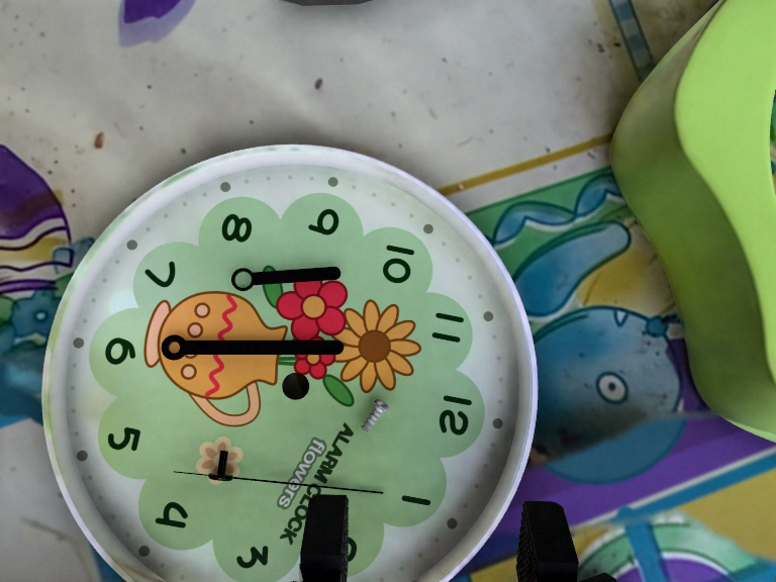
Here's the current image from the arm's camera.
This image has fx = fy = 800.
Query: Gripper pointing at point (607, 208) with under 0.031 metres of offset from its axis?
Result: No
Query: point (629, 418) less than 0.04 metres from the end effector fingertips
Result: No
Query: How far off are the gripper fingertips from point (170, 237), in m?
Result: Roughly 0.103 metres
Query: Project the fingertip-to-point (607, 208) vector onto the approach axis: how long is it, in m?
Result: Roughly 0.093 metres
